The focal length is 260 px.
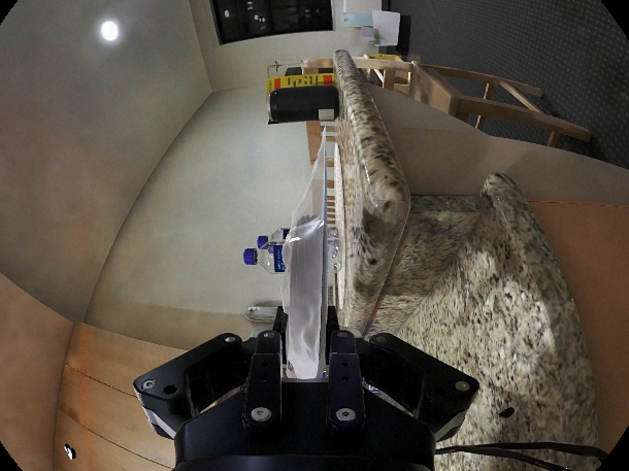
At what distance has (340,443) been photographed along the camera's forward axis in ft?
0.189

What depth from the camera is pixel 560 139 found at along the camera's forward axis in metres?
0.663

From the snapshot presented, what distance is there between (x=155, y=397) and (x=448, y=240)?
0.263m

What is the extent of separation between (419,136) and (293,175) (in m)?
1.824

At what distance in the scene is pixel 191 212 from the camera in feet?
6.139

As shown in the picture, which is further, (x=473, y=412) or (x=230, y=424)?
(x=473, y=412)

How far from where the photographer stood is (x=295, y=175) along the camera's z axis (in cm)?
203.9

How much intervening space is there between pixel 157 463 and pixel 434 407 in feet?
4.021

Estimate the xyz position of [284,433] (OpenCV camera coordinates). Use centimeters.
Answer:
(-0.9, 6.0, 6.2)

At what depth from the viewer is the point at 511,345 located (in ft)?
0.485

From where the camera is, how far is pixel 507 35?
2.517 ft

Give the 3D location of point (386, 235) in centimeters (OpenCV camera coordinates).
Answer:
(5.8, 0.0, 20.4)

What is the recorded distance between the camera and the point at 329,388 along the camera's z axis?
77mm

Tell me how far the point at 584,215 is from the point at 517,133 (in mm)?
1149

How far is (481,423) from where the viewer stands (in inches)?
6.37

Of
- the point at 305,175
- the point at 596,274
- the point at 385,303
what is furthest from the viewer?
the point at 305,175

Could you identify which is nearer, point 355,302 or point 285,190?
point 355,302
